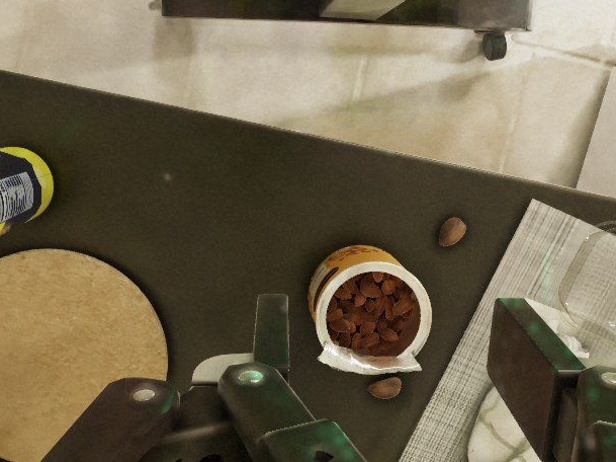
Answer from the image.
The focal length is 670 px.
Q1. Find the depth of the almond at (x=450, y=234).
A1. approx. 534mm

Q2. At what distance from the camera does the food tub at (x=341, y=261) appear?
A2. approx. 503mm

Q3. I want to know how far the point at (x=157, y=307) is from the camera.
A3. approx. 532mm

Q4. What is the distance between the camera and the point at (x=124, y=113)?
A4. approx. 502mm

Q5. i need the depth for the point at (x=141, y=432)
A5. approx. 104mm

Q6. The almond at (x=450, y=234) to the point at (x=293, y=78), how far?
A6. approx. 770mm

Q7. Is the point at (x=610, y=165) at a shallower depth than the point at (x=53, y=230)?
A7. nope

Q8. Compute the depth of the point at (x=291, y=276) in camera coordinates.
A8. approx. 538mm

